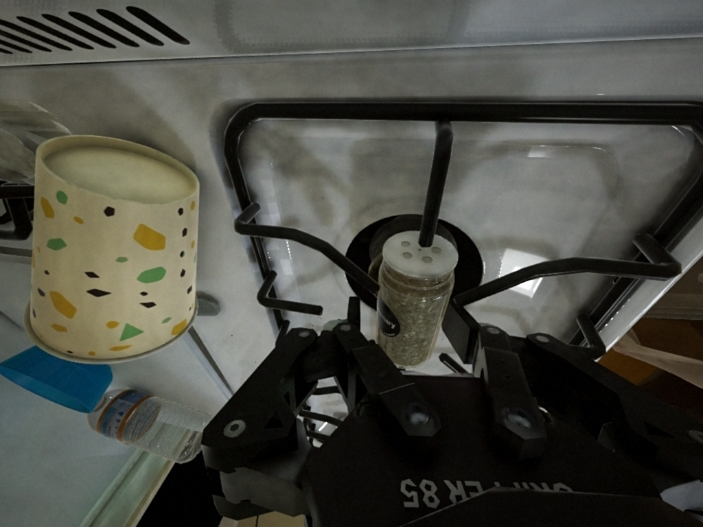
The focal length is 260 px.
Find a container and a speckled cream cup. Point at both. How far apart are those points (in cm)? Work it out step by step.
Container: at (414, 308), depth ≈ 13.5 cm
Speckled cream cup: at (144, 270), depth ≈ 13.5 cm
Offset in the image plane ≈ 14.3 cm
Depth offset = 13.5 - 13.5 = 0.0 cm
Distance = sqrt(offset in the image plane^2 + depth offset^2) = sqrt(14.3^2 + 0.0^2) = 14.3 cm
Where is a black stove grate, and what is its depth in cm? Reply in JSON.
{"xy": [446, 114], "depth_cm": 11.1}
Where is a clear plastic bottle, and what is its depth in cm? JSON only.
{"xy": [132, 420], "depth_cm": 37.0}
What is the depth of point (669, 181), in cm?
11.7
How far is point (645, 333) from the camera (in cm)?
40.0
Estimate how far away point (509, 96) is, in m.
0.103
